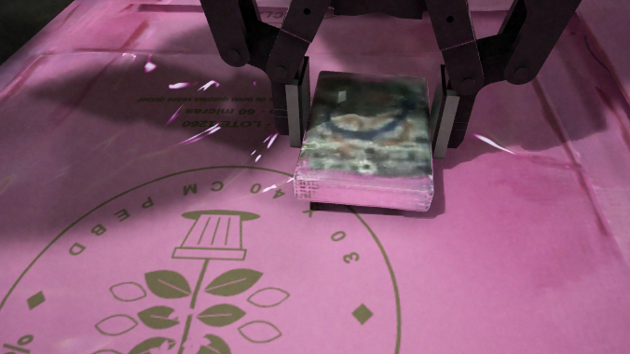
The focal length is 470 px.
What's the depth of the patterned block at (381, 154) in this frame? 198 millimeters
Give the depth of the surface at (297, 227) relative to the camera. 201 millimeters
Which is farther from the spot the photo was taken from, the surface at (239, 192) or the surface at (317, 67)? the surface at (317, 67)
Need depth of the surface at (251, 193) from the camera. 218 millimeters
Of the two, the surface at (279, 290) and the surface at (540, 144), which is closest to the camera? the surface at (279, 290)
I need to know: is the surface at (530, 255) over 400 millimeters from the camera? Write 1 for yes and 0 for no. 0
